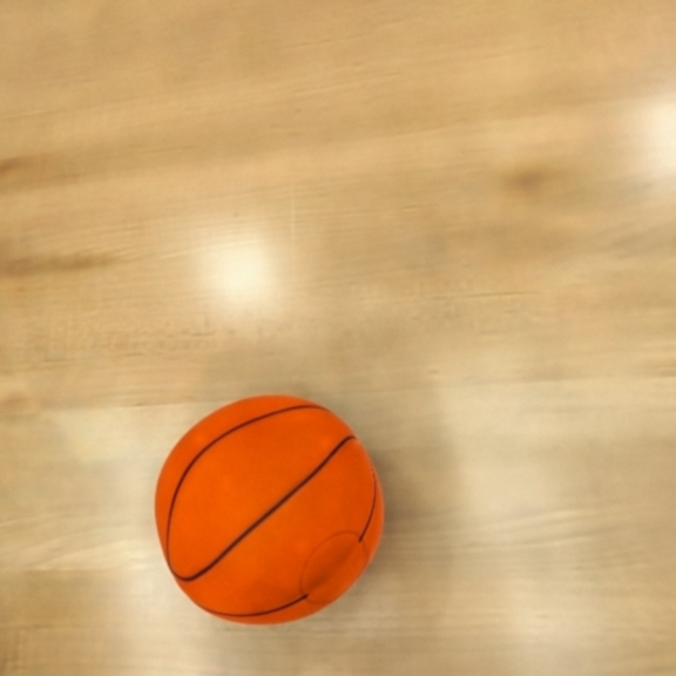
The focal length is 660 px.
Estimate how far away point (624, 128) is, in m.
0.307
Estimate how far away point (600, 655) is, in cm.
25.7
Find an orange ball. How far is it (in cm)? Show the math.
Pixel: (275, 465)
Edge pixels: (160, 546), (376, 474)
Apparent span = √((376 − 160)² + (546 − 474)²) = 228 px
Real span ≈ 8.3 cm
Distance = focal length × real span / apparent span = 660 × 8.3 / 228 = 24.0 cm
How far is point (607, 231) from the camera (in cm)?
29.7
